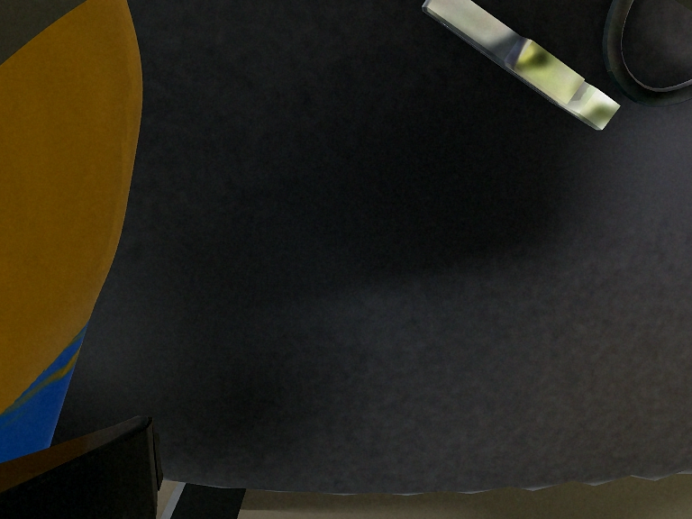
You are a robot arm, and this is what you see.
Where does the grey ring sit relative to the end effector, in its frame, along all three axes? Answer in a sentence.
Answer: You'd move 10.2 centimeters to the right, 3.6 centimeters up and 20.3 centimeters forward.
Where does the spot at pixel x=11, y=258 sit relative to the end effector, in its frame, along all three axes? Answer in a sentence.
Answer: You'd move 9.0 centimeters to the left, 1.7 centimeters up and 4.5 centimeters forward.
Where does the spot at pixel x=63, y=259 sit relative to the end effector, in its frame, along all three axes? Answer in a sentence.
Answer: You'd move 8.8 centimeters to the left, 1.0 centimeters up and 6.3 centimeters forward.
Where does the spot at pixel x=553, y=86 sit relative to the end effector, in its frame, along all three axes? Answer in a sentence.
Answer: You'd move 5.1 centimeters to the right, 4.3 centimeters up and 16.5 centimeters forward.
